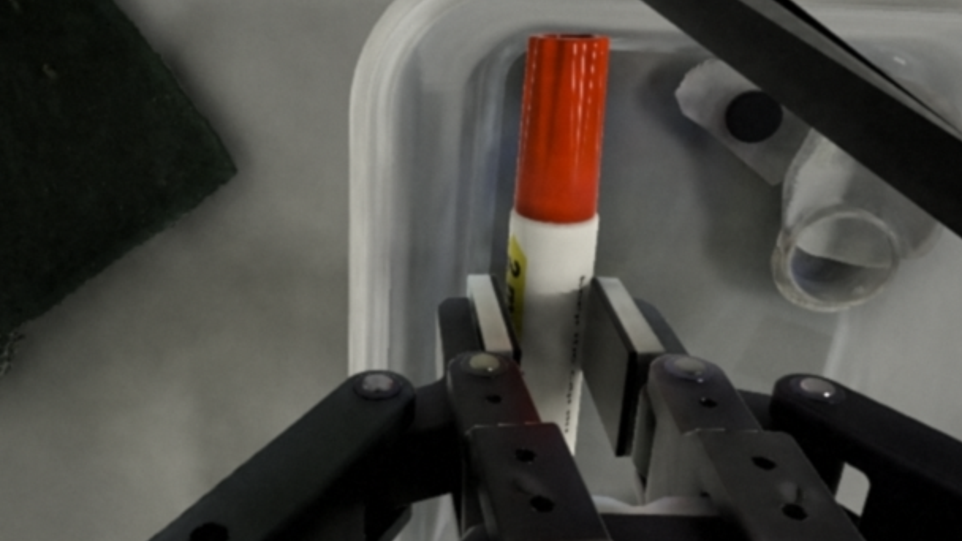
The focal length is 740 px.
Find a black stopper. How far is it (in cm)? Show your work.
Pixel: (757, 108)
Endpoints: (730, 101), (774, 134)
Span in pixels = √((774 - 730)² + (134 - 101)²) = 55 px
Physical span ≈ 1.0 cm
Depth = focal length · physical span / span in pixels = 740 · 1.0 / 55 = 13.5 cm
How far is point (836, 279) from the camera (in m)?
0.155
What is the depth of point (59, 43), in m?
0.174
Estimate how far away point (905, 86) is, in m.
0.134
